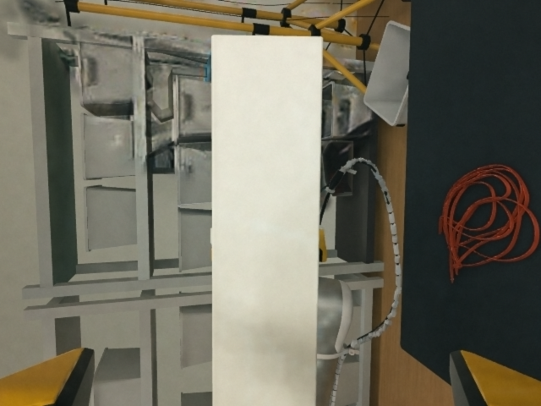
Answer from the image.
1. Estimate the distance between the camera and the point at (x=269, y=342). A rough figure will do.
approximately 19 cm
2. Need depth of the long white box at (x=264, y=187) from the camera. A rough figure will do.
approximately 19 cm
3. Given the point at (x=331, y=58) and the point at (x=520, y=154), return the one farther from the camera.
the point at (x=331, y=58)
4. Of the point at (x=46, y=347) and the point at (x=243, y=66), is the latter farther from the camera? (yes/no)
no
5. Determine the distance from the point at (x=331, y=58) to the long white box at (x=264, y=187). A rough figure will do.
approximately 171 cm
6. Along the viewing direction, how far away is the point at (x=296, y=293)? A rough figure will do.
approximately 19 cm
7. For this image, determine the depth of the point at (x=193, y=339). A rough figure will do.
approximately 176 cm
